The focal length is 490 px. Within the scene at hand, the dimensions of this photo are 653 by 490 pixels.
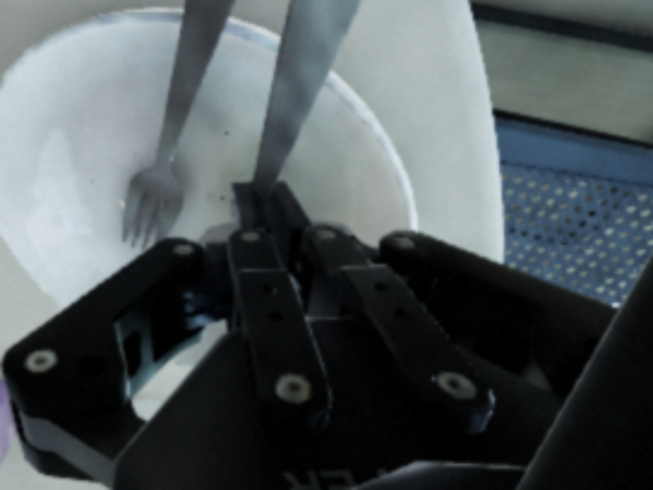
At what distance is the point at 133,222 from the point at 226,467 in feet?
0.65

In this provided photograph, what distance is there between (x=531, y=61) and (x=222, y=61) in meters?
0.92

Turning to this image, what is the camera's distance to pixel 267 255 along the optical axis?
122mm

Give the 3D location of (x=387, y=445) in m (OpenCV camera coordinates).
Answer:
(0.007, 0.031, 0.083)

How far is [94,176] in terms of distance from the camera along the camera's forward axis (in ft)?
0.73

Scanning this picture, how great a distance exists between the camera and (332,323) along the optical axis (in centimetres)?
10.8

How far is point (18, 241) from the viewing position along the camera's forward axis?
0.666 ft

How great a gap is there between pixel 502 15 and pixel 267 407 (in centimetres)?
96.6

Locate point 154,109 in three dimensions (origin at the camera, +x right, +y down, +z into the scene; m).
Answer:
(-0.077, -0.059, 0.202)

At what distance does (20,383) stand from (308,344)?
51mm

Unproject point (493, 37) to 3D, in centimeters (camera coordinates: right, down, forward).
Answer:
(24.3, -35.0, 97.2)

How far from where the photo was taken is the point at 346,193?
218mm

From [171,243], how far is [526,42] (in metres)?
0.98

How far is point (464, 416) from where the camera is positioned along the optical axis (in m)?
0.09

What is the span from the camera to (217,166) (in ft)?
0.73

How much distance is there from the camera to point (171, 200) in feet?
0.74

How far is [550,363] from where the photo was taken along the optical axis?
11.4cm
